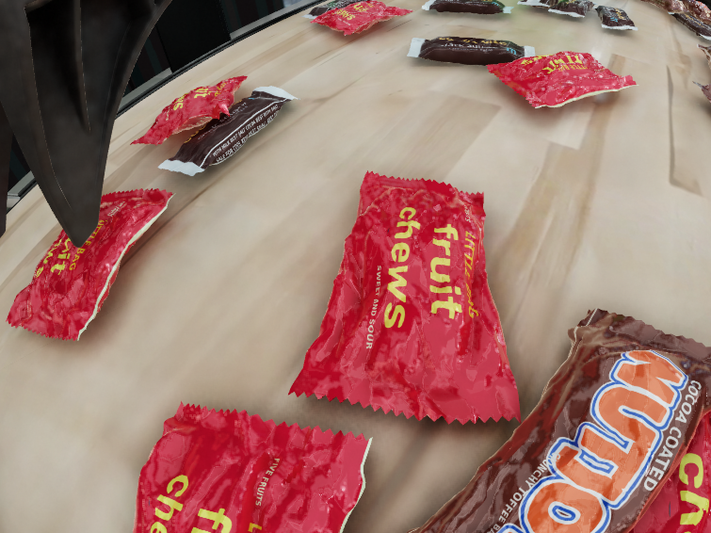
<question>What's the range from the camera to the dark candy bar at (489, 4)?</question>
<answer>About 10.9 in</answer>
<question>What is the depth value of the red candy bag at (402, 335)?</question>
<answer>About 3.7 in</answer>
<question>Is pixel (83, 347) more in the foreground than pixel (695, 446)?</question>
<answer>No</answer>
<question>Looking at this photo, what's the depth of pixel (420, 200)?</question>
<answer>About 4.8 in</answer>
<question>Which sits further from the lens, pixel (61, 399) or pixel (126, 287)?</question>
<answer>Pixel (126, 287)</answer>
